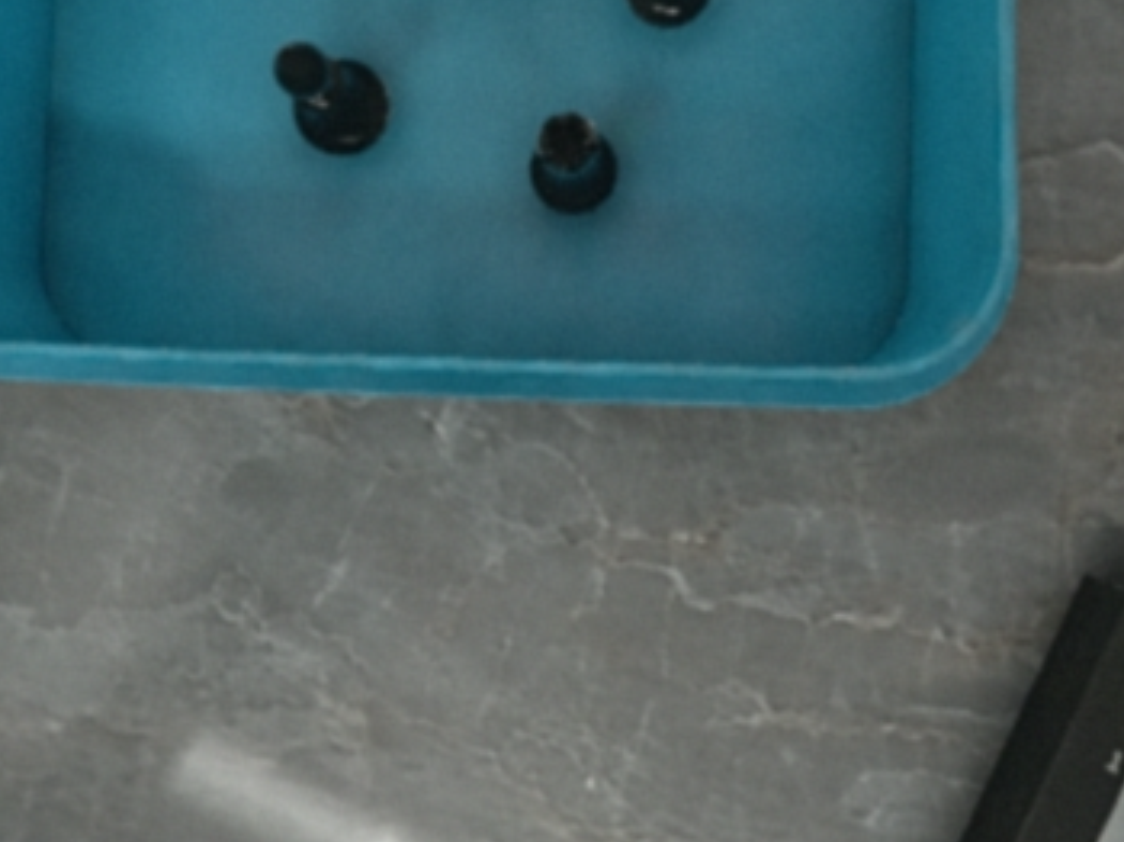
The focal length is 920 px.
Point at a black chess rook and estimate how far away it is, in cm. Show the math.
Location: (586, 184)
Endpoints: (530, 163), (615, 163)
Size in pixels = 615 - 530 = 85 px
Actual size ≈ 1.7 cm
Distance from the camera = focal length · actual size / size in pixels = 920 · 1.7 / 85 = 18.4 cm
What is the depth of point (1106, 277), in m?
0.19
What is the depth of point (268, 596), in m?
0.20
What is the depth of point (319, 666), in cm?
19.5
